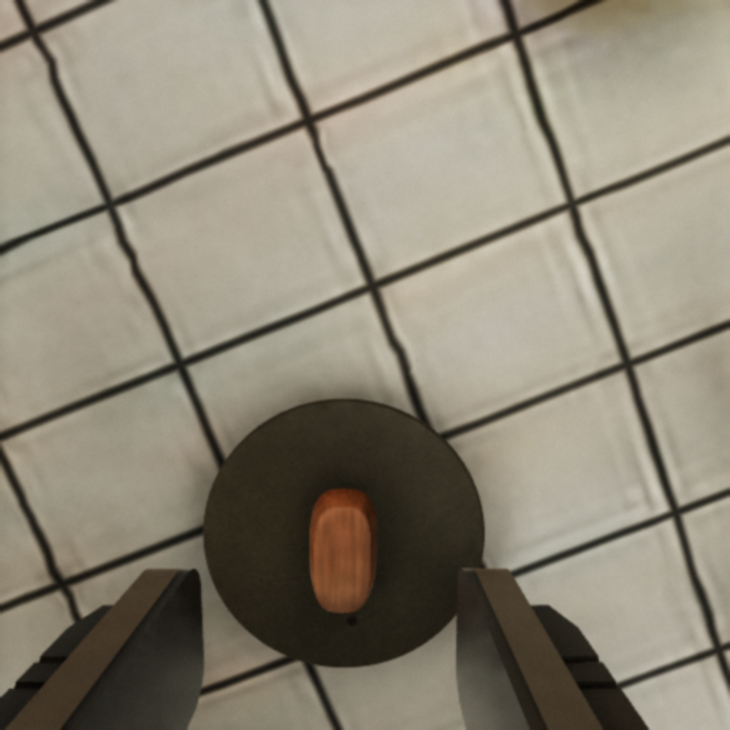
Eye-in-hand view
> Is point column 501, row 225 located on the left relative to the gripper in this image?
No.
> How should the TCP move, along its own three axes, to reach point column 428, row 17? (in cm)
Right by 1.9 cm, up by 11.0 cm and forward by 4.6 cm.
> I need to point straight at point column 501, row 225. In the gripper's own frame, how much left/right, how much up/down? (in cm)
Right by 3.6 cm and up by 6.7 cm.
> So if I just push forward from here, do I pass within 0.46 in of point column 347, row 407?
No.
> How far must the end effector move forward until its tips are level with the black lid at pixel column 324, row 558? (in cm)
2.4 cm.
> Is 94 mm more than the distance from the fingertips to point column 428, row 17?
No.
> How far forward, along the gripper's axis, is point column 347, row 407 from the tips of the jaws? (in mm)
33 mm.
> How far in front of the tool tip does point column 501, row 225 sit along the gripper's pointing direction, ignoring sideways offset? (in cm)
4.6 cm.
